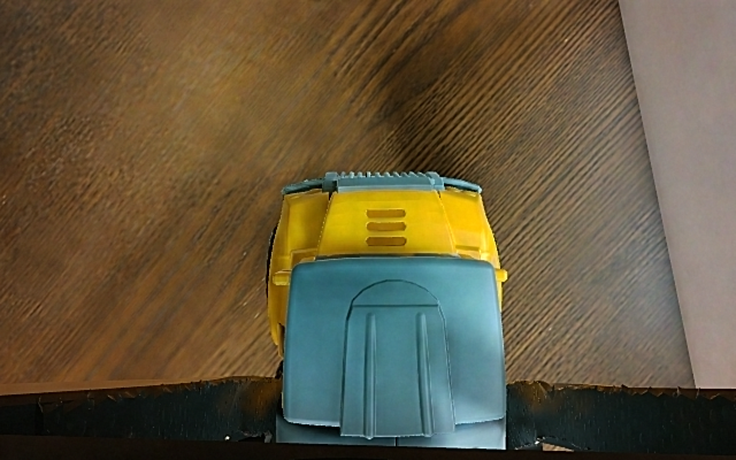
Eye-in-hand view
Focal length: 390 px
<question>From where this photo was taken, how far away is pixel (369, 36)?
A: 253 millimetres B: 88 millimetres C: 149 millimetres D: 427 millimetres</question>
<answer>C: 149 millimetres</answer>
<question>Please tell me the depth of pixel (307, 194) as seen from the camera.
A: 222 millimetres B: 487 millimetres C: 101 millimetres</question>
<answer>C: 101 millimetres</answer>
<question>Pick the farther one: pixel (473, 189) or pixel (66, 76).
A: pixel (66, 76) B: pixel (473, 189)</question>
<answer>A: pixel (66, 76)</answer>
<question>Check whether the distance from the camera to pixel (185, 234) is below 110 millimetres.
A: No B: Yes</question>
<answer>A: No</answer>
